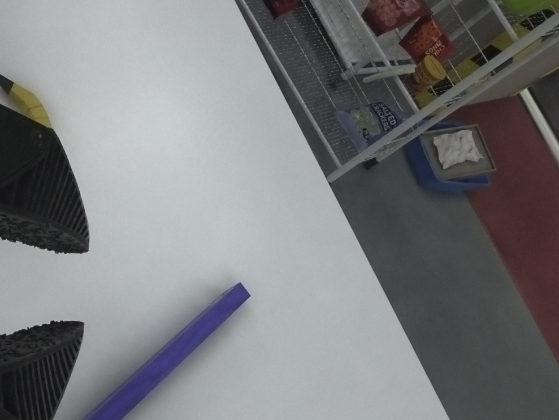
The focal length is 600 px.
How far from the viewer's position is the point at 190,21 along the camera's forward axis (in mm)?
434

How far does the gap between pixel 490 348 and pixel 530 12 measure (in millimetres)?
1001

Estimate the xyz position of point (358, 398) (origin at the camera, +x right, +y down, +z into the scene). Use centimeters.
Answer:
(5.0, 12.0, 38.3)

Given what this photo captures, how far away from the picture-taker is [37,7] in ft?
1.18

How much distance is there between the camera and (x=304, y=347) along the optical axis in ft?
1.23

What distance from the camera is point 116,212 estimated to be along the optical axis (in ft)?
1.10

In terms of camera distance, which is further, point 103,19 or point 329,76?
point 329,76

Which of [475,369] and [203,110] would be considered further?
[475,369]

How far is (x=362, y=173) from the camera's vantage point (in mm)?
1798

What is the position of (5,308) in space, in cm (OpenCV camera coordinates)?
(-12.7, 4.6, 28.1)

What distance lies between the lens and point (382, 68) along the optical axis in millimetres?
1938

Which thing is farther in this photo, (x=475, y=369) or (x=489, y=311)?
(x=489, y=311)

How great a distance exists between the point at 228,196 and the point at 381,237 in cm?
138.1

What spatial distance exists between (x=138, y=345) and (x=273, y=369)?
3.34 inches

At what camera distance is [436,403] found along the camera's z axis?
1.383 feet

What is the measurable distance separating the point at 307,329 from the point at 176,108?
0.17 m

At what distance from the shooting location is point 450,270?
1.86 metres
